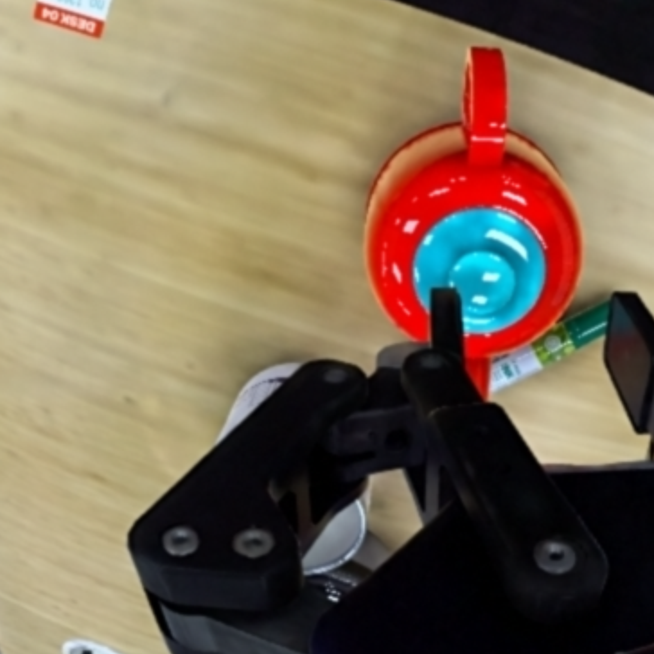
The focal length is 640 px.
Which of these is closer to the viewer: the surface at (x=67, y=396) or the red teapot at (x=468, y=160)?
the red teapot at (x=468, y=160)

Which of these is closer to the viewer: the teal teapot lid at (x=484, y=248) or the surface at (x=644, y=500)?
the surface at (x=644, y=500)

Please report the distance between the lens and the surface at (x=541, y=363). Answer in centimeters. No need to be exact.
35 centimeters

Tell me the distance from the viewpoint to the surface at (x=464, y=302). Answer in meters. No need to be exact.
0.26 meters

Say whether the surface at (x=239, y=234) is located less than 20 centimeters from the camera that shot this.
nope

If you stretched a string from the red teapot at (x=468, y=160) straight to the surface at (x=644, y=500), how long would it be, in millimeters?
189 millimeters

